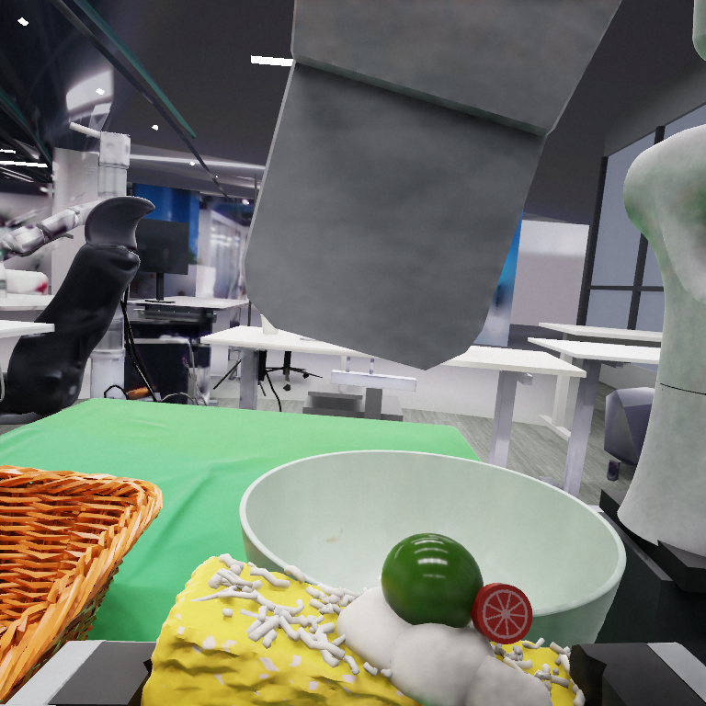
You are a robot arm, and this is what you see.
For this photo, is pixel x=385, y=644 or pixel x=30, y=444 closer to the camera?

pixel x=385, y=644

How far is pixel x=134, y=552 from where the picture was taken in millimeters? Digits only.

433

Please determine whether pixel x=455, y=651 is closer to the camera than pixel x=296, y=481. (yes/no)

Yes.

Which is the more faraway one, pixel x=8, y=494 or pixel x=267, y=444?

pixel x=267, y=444

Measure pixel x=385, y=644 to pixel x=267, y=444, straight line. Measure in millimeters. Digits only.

684

